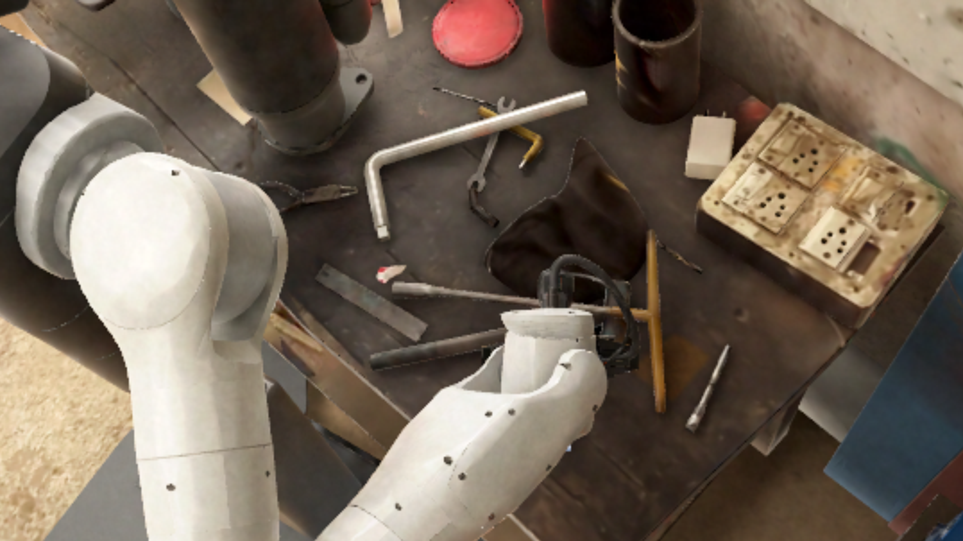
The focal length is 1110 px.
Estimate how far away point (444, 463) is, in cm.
80.0
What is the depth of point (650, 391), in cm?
115.3
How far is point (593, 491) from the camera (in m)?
1.125
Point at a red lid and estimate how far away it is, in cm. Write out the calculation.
Location: (468, 24)
Edge pixels: (431, 34), (522, 34)
Apparent size = 522 - 431 = 91 px
Actual size ~ 11.0 cm
Depth = focal length * actual size / apparent size = 1110 * 11.0 / 91 = 134.2 cm
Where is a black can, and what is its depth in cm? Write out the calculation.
Location: (668, 61)
Edge pixels: (615, 62), (699, 62)
Apparent size = 699 - 615 = 84 px
Actual size ~ 8.9 cm
Depth = focal length * actual size / apparent size = 1110 * 8.9 / 84 = 117.6 cm
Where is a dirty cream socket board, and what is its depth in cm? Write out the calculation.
Location: (818, 246)
Edge pixels: (734, 159), (905, 265)
Apparent size = sqrt((905 - 734)**2 + (265 - 159)**2) = 201 px
Actual size ~ 20.3 cm
Depth = focal length * actual size / apparent size = 1110 * 20.3 / 201 = 112.1 cm
